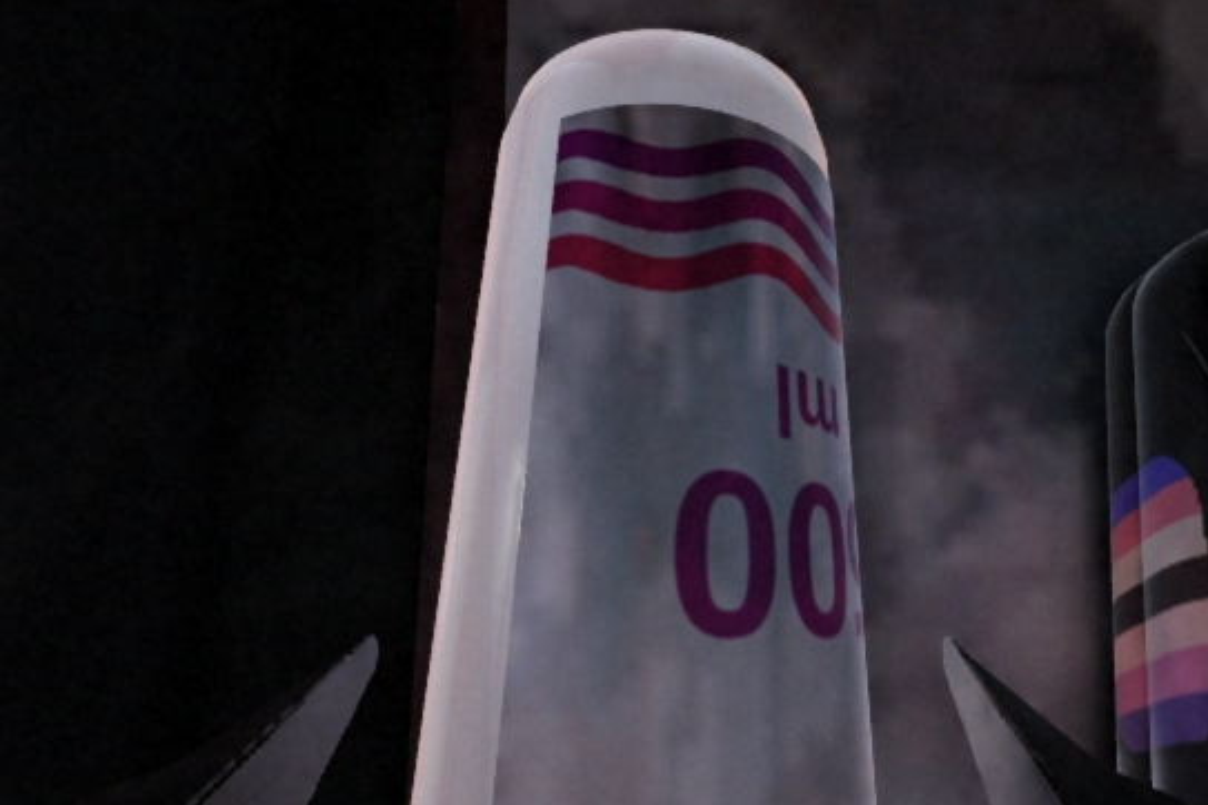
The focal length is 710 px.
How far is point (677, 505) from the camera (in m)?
0.08
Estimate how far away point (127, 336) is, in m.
0.13
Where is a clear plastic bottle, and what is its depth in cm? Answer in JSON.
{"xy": [610, 741], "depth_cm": 7.5}
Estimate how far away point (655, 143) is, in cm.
10.3
